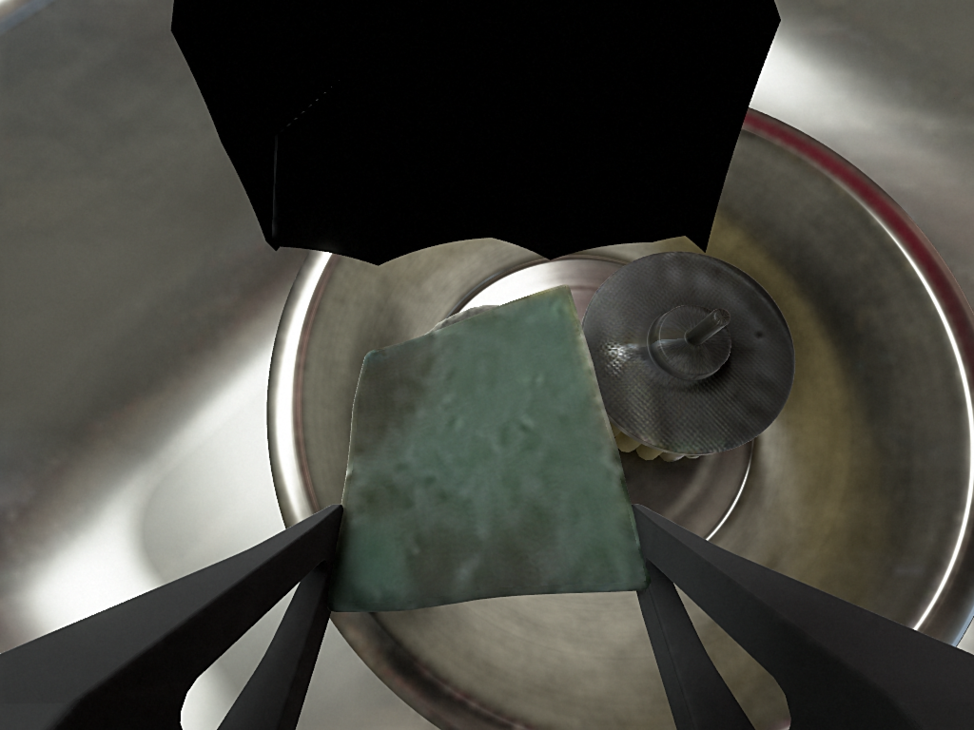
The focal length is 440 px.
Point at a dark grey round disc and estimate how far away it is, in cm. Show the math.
Position in the image: (662, 341)
Endpoints: (664, 252), (720, 452)
Apparent span = sqrt((720 - 664)^2 + (452 - 252)^2) = 208 px
Real span: about 9.2 cm
Distance from the camera = focal length * real span / apparent span = 440 * 9.2 / 208 = 19.5 cm
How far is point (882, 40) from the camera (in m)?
0.24
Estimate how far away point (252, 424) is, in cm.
24.1
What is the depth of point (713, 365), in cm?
18.0
